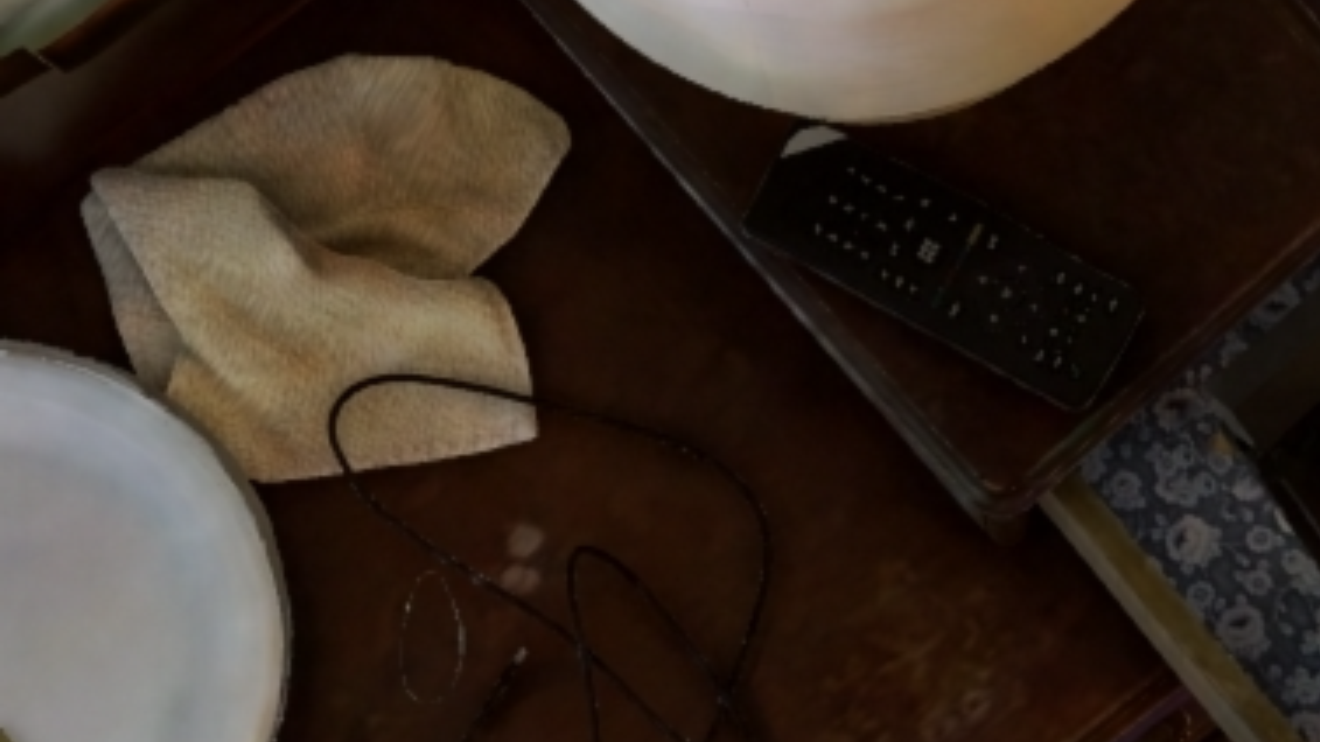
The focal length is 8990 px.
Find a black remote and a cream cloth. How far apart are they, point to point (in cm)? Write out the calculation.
Black remote: at (926, 278), depth ≈ 366.7 cm
Cream cloth: at (267, 327), depth ≈ 376.4 cm
Gap in the image plane ≈ 28.5 cm
Depth gap = 376.4 - 366.7 = 9.7 cm
Total distance = sqrt(gap in the image plane^2 + depth gap^2) = sqrt(28.5^2 + 9.7^2) = 30.1 cm
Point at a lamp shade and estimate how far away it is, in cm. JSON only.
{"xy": [1013, 22], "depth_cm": 331.5}
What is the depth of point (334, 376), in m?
3.773
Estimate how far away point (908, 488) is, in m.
3.804
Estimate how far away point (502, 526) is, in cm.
379.3
